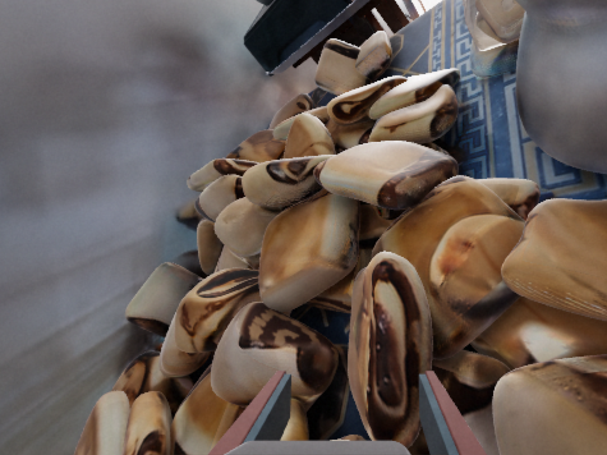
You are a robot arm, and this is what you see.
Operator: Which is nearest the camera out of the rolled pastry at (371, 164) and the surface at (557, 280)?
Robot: That would be the surface at (557, 280).
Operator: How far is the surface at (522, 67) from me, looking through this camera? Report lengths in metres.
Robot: The depth is 0.164 metres.
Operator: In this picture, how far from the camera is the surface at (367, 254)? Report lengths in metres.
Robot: 0.282 metres from the camera.
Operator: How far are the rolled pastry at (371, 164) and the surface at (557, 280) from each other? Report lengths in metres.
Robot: About 0.174 metres apart.
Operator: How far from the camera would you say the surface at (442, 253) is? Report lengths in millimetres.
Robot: 188 millimetres, roughly.
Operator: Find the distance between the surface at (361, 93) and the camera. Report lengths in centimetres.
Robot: It's roughly 37.2 centimetres from the lens.
